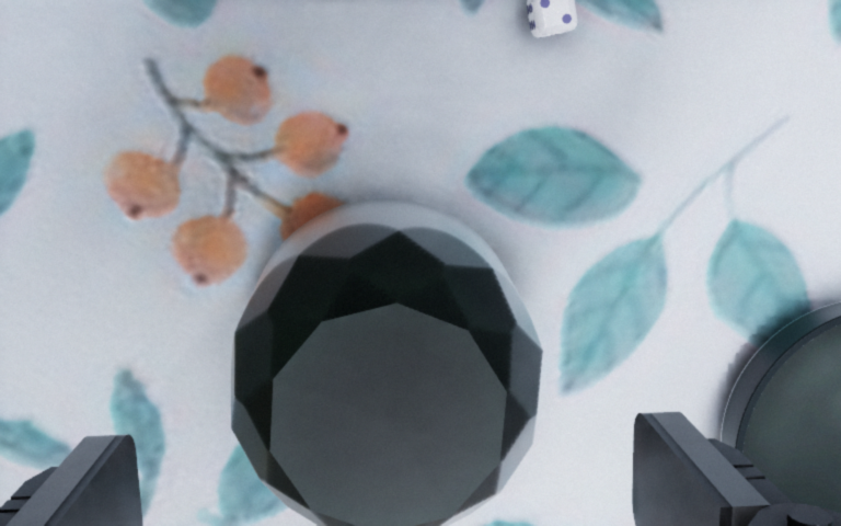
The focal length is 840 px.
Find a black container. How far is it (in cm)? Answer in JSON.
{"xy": [386, 364], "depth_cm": 17.0}
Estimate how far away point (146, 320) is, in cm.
23.3
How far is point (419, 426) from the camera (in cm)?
17.3
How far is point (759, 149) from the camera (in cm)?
23.3
